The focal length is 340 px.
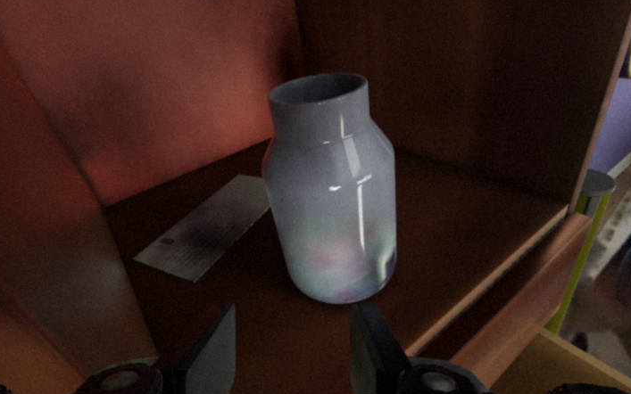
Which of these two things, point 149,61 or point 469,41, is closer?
point 469,41

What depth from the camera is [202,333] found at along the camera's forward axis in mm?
72

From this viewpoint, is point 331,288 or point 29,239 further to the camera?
point 331,288

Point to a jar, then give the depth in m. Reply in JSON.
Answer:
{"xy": [332, 195], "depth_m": 0.193}

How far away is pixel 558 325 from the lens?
63.6 cm

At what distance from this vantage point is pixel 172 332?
24.7 centimetres

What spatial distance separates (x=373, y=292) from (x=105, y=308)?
0.547ft

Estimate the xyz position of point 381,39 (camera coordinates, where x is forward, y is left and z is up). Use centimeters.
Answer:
(38.9, -7.4, 17.6)

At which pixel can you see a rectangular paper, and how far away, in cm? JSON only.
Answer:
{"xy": [231, 212], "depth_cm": 36.8}

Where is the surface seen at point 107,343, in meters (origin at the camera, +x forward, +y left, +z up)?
(0.127, 0.079, -0.056)

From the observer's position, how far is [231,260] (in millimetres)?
304

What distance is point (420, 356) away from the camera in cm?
21.9

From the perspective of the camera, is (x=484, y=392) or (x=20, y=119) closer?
(x=484, y=392)

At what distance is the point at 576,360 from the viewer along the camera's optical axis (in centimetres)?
35.2

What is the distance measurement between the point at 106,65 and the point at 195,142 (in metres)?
0.133

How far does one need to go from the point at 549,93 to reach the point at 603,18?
58mm

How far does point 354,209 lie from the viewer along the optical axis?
20.0 cm

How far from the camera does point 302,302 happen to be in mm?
253

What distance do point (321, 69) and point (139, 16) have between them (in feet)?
0.778
